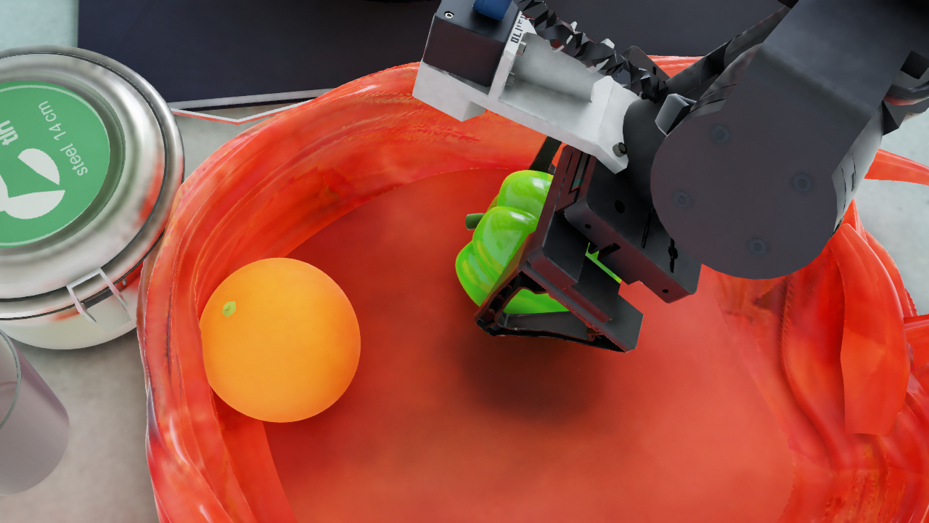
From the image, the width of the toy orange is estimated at 0.07 meters.
